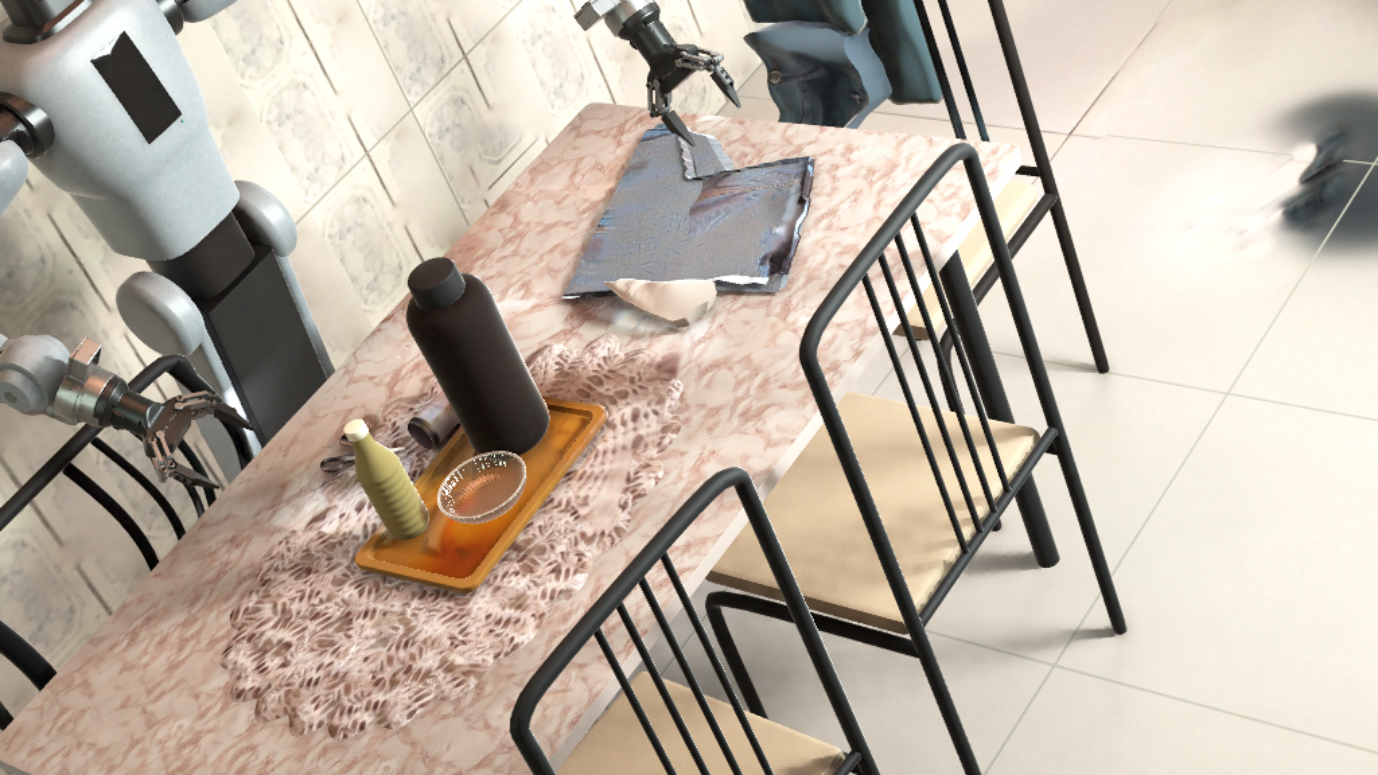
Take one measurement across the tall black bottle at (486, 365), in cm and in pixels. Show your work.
Actual size ≈ 11.1 cm
Endpoints: (441, 388), (517, 350)
Apparent size = √((517 - 441)² + (388 - 350)²) = 85 px
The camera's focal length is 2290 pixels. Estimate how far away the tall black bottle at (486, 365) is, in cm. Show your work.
Depth = focal length × actual size / apparent size = 2290 × 11.1 / 85 = 299.0 cm
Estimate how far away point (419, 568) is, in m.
2.925
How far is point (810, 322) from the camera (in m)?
2.734
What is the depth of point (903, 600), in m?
2.982
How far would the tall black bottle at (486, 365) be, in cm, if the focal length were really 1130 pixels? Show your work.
Depth = focal length × actual size / apparent size = 1130 × 11.1 / 85 = 147.6 cm
